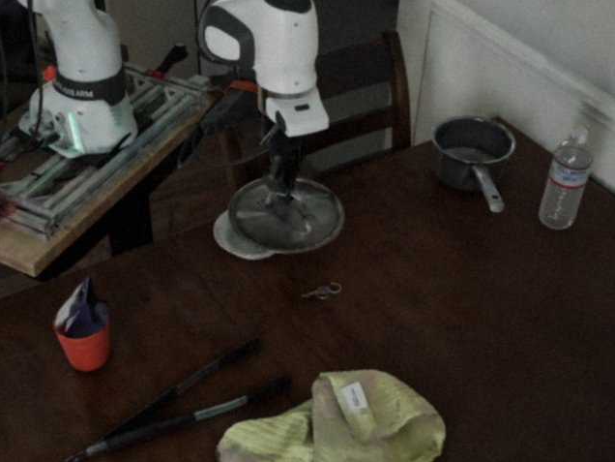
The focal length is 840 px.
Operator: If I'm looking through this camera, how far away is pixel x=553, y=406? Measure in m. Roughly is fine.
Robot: 1.2
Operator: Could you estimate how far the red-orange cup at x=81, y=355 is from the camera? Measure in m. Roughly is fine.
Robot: 1.2
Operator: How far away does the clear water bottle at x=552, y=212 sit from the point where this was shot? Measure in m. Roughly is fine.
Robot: 1.5
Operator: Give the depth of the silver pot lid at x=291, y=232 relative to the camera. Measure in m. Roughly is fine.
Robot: 1.3
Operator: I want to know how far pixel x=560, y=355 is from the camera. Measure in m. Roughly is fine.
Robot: 1.3
